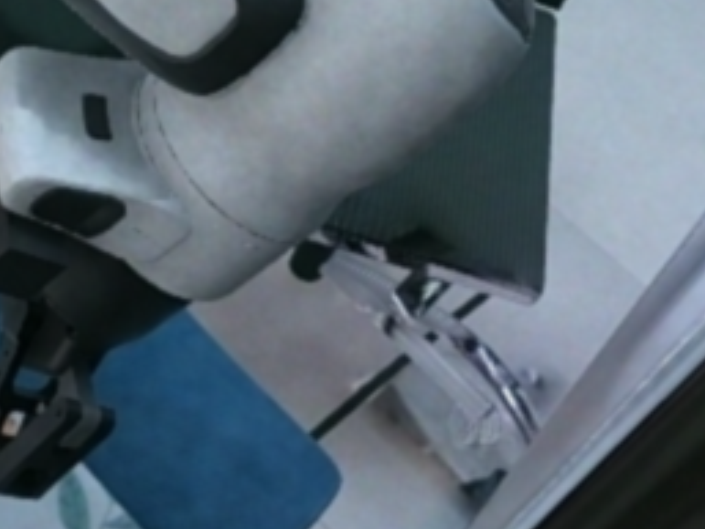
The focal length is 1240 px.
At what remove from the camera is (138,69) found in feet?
1.533

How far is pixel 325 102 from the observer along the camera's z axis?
40.9cm

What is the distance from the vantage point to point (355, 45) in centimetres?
39.7

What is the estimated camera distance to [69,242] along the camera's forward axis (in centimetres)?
47.5

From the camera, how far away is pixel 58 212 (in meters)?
0.431

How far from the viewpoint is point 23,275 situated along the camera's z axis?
0.436 m

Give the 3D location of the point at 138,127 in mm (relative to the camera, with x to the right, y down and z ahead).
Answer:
(-78, -50, 446)

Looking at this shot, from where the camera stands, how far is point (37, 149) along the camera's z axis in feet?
1.376

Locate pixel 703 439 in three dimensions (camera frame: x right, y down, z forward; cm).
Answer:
(9.5, 4.7, 35.0)

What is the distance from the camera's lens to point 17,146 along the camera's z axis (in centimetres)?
41.9

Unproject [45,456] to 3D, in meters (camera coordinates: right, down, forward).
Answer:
(-0.122, 0.075, 0.499)

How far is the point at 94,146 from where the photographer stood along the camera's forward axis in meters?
0.433
